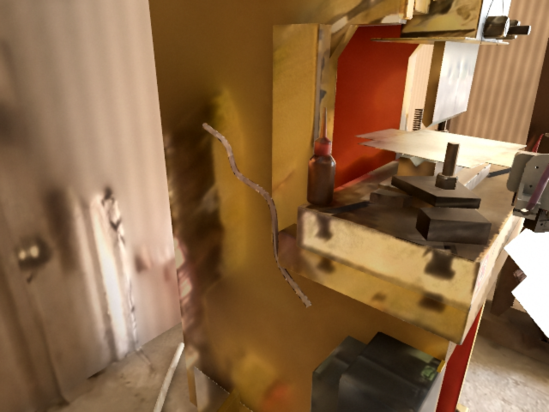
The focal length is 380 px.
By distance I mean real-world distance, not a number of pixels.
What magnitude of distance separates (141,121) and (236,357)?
0.829 meters

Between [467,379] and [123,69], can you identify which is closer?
[123,69]

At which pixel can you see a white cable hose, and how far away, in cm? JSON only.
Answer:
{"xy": [171, 372], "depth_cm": 137.5}

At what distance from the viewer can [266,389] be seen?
0.880 m

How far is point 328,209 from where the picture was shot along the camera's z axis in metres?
0.552

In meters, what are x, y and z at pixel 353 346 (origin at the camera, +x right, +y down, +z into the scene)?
(0.134, 0.237, 0.636)

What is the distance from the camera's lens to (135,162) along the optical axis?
1.302 metres

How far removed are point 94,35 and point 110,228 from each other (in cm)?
60.8

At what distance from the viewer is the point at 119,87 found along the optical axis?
1.192 metres

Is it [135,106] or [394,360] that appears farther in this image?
[135,106]

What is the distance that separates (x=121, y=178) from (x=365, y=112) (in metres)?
0.853

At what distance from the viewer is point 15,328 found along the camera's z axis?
1.134m

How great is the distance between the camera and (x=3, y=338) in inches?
43.78

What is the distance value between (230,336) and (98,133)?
74.9 cm

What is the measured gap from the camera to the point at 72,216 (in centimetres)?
118.3

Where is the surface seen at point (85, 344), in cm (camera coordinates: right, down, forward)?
(-67.0, 49.0, 133.2)

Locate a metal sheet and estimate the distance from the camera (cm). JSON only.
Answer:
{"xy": [491, 148], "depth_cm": 60.4}

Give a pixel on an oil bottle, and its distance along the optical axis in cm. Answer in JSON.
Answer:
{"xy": [316, 170], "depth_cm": 54.0}

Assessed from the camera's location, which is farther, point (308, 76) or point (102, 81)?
point (102, 81)

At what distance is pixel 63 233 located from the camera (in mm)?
1173
